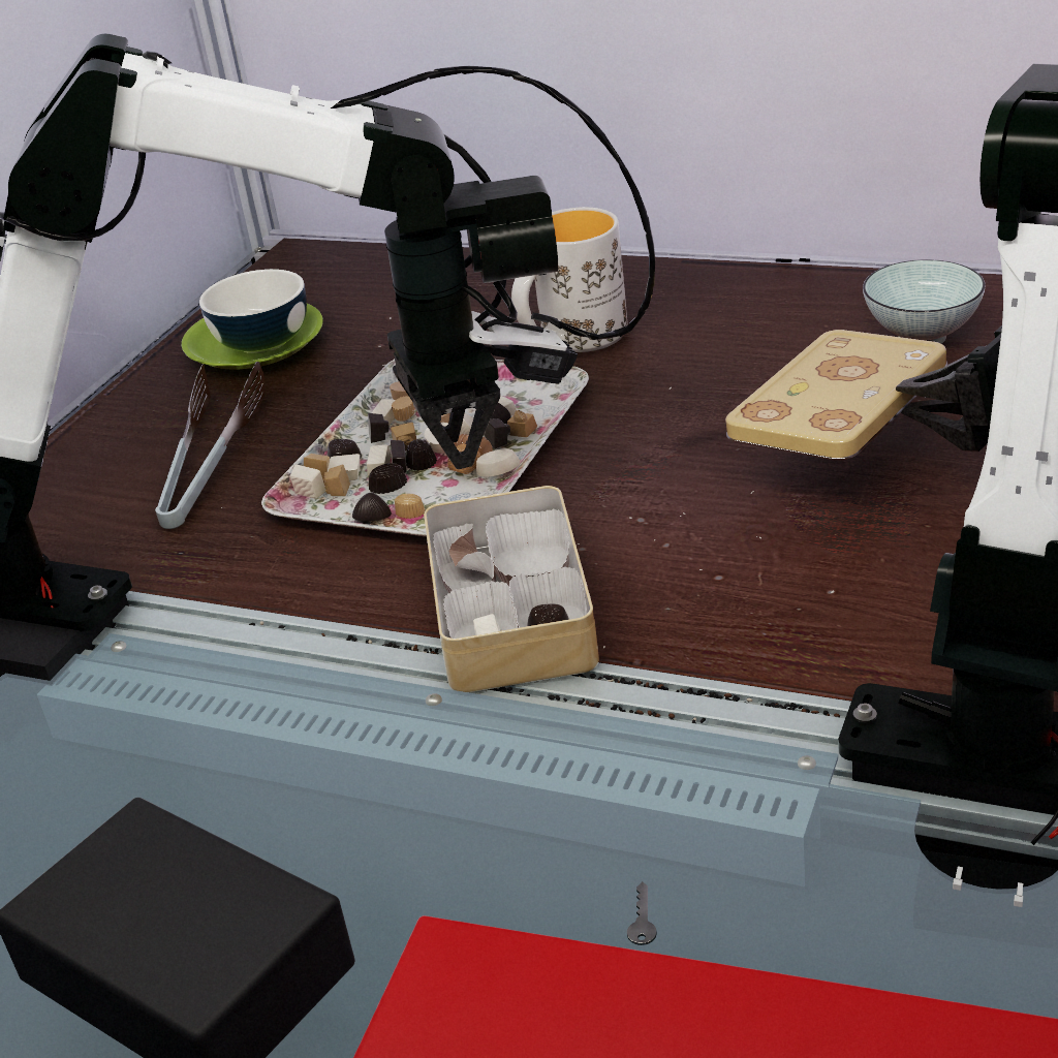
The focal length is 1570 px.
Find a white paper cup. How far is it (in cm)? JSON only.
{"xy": [533, 547], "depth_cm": 130.1}
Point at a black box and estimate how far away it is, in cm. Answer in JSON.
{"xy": [230, 978], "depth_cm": 87.7}
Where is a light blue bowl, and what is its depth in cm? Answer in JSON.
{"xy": [922, 301], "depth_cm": 155.1}
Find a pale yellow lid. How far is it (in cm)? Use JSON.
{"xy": [863, 376], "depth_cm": 132.5}
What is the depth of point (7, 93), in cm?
156.6
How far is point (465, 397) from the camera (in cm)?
122.6
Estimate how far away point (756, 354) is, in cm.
154.9
